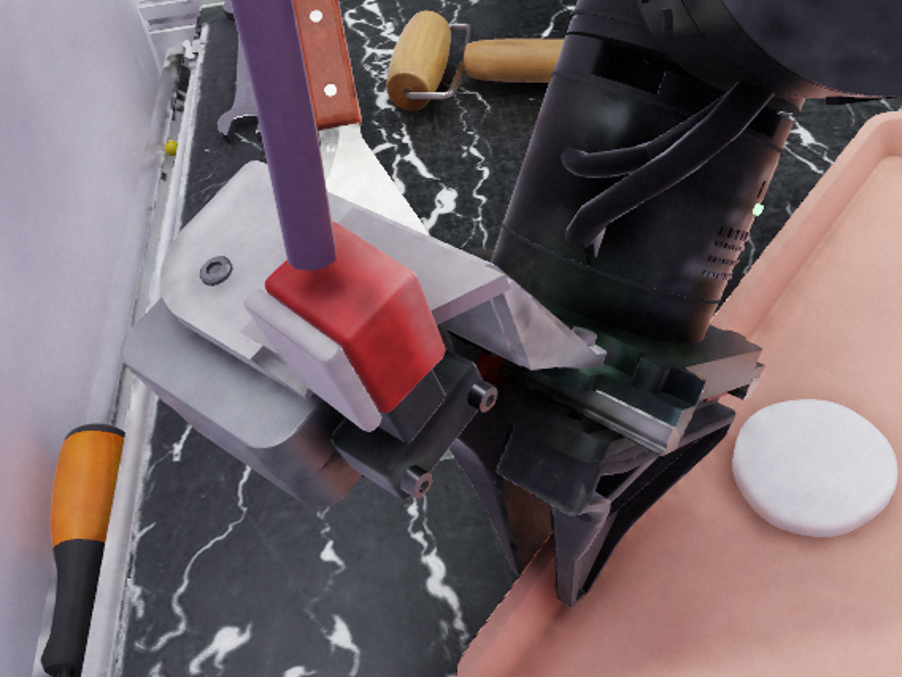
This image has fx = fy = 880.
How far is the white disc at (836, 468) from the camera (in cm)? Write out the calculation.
Physical size ≈ 5.5 cm
Opposite edges: (732, 468), (897, 468)
Size in pixels = 897 - 732 = 165 px
Distance from the camera = focal length * physical size / size in pixels = 880 * 5.5 / 165 = 29.3 cm
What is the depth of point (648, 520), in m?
0.308
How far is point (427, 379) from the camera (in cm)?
13.3
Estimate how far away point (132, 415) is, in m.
0.398
